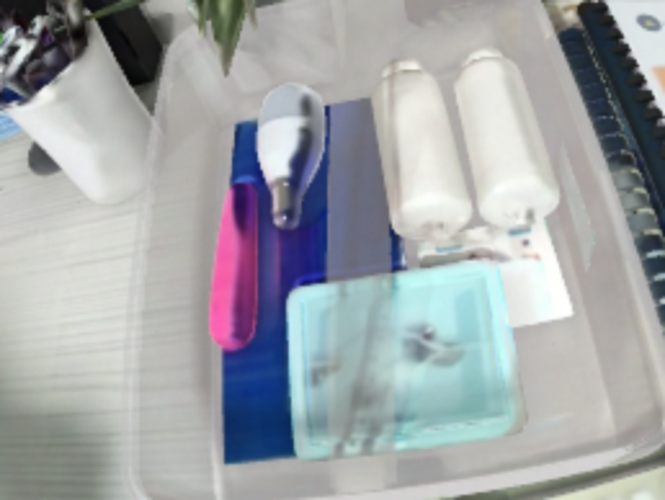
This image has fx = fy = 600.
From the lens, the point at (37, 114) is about 34.0 cm away.
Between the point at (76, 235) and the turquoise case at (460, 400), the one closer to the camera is the turquoise case at (460, 400).
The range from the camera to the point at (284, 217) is 35.2 cm.
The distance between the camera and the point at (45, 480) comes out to 34.2 cm.
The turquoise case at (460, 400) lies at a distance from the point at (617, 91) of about 21.0 cm.
